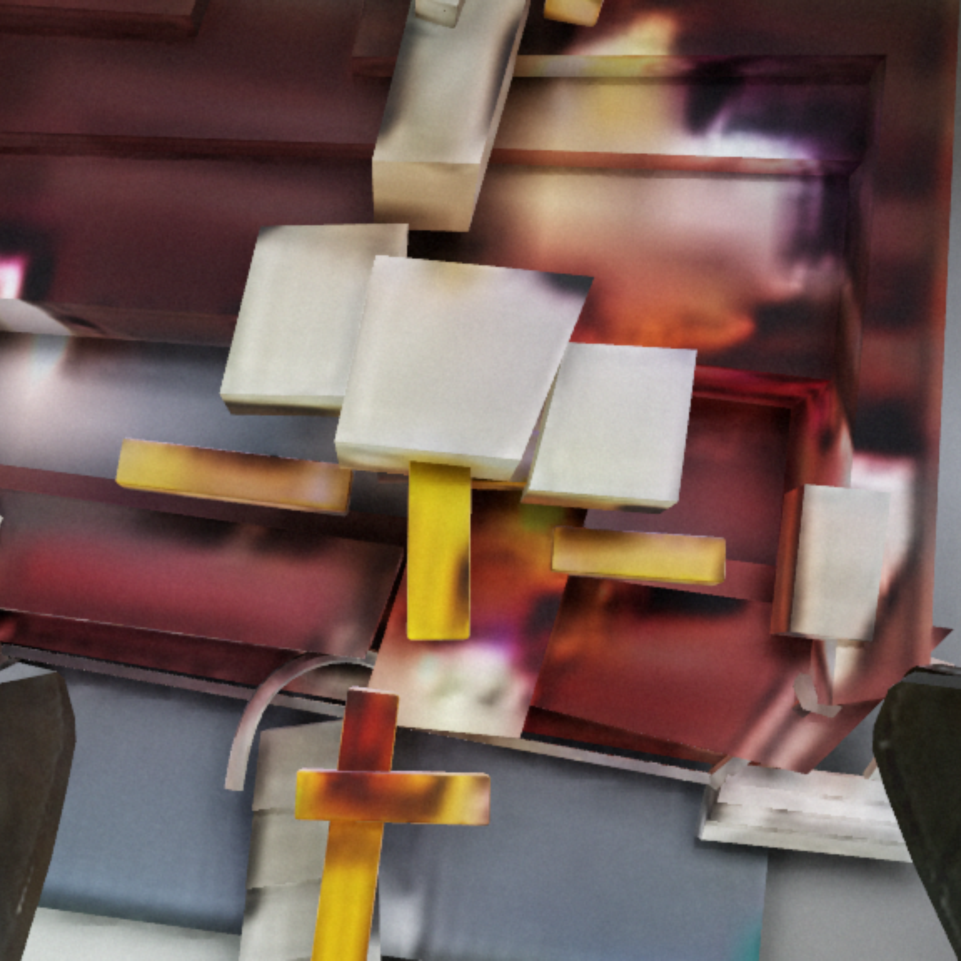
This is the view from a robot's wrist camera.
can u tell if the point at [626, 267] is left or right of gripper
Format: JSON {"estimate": "right"}
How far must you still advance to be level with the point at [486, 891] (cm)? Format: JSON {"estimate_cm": 3.5}
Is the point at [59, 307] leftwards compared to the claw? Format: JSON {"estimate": true}
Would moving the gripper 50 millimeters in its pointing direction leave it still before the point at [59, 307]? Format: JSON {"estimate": true}
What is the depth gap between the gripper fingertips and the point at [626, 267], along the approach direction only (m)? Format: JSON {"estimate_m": 0.106}
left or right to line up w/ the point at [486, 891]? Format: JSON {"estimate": "right"}
